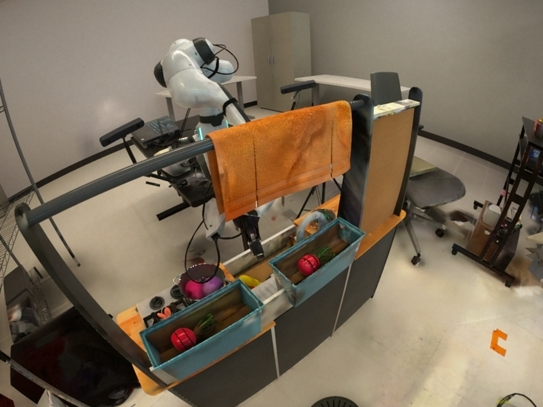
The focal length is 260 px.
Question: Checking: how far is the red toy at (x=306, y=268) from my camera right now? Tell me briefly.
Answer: About 609 mm from the camera.

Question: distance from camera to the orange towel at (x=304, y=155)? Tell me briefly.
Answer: 483 mm from the camera.

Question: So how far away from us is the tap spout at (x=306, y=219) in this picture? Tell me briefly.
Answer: It's roughly 665 mm from the lens.

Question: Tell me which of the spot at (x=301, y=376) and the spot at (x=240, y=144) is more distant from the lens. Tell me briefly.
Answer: My answer is the spot at (x=301, y=376).

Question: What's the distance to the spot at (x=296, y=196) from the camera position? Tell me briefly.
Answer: It's 2189 mm away.

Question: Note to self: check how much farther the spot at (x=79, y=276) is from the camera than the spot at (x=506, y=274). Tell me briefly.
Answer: The spot at (x=79, y=276) is farther by 330 mm.

